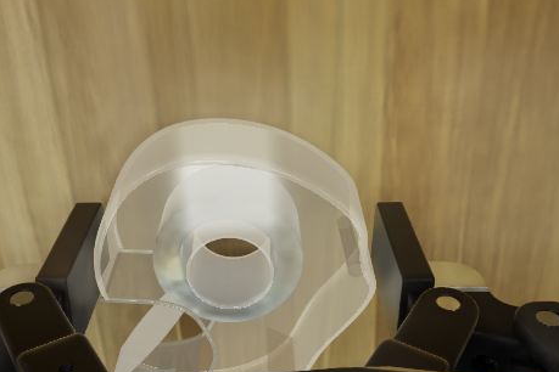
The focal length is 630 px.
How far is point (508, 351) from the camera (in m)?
0.12
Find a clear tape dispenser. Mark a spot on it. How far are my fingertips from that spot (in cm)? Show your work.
Where the fingertips would meet: at (240, 222), depth ≈ 18.2 cm
Clear tape dispenser: at (294, 209), depth ≈ 15.1 cm
Ahead = object depth - fingertip depth = 15.1 - 18.2 = -3.1 cm
Right of the fingertips ≈ 1.4 cm
Down from the fingertips ≈ -0.6 cm
Distance = sqrt(ahead^2 + right^2 + down^2) = sqrt((-3.1)^2 + 1.4^2 + (-0.6)^2) = 3.5 cm
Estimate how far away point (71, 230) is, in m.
0.15
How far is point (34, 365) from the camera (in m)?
0.10
